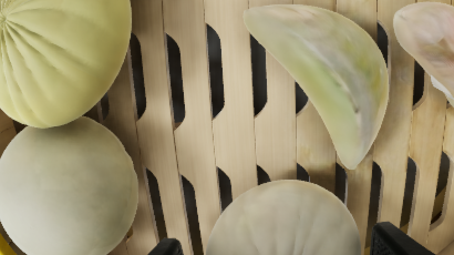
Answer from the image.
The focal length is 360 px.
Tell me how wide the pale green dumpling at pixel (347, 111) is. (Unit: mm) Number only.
25

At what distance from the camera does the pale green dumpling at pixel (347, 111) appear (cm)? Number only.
9.4

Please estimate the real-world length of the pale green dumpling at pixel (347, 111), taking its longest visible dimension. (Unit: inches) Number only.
1.7

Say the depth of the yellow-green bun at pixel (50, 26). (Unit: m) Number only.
0.071

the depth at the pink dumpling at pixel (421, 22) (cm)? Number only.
8.9

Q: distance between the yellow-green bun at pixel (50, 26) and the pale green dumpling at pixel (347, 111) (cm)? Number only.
7.9

